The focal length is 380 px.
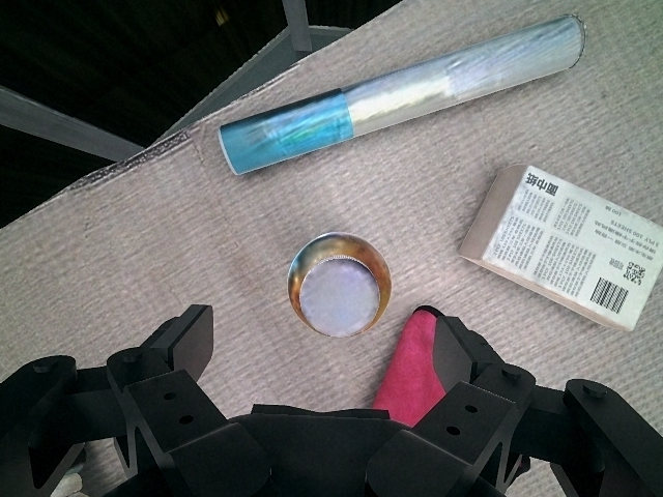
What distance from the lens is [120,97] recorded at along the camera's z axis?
70.9 centimetres

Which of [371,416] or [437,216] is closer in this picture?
[371,416]

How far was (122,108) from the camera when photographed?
73.7 centimetres

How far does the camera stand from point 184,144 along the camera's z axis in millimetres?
352

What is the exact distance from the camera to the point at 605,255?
0.305m

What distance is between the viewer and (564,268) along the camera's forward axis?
304mm

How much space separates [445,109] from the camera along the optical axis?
353 mm

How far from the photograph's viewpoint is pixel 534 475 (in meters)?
0.372

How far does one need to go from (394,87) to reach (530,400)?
27.1cm

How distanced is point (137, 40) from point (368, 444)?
0.743 m

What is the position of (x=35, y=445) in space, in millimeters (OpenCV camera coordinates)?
(-72, 48, 93)

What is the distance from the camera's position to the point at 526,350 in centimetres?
36.6

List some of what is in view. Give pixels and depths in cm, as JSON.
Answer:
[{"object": "tissue pack", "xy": [561, 230], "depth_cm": 30.3}]

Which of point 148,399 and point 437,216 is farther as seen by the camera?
point 437,216

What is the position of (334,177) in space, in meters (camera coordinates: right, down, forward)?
(0.002, -0.066, 0.356)

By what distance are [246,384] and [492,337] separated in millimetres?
239

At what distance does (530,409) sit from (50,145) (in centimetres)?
81.8

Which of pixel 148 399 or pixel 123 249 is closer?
pixel 148 399
